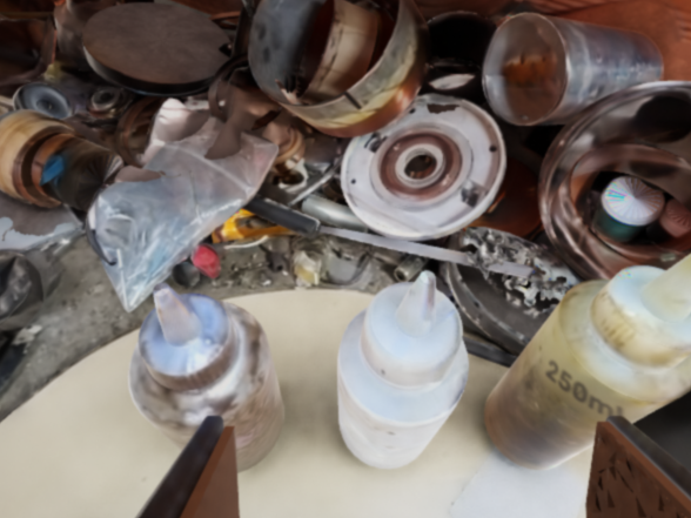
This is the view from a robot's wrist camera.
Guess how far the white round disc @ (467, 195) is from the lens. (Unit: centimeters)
Around 27.0 centimeters
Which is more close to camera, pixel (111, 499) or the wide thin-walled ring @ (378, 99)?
Pixel (111, 499)
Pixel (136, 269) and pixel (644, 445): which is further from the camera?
Pixel (136, 269)
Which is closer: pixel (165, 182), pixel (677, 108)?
Pixel (677, 108)
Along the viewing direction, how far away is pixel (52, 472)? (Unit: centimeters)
Around 21.5 centimeters
